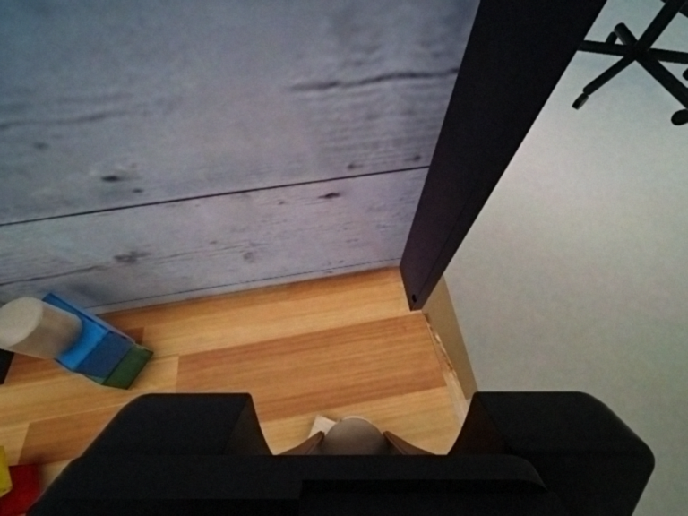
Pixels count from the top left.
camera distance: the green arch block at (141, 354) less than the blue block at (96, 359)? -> No
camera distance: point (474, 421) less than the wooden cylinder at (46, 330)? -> Yes
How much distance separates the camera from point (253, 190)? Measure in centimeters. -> It's 16.9 cm away.
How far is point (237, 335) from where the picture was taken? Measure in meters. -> That's 0.250 m.
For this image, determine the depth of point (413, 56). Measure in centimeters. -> It's about 12.1 cm away.
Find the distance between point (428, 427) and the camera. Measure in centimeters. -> Estimated at 21.6 cm.
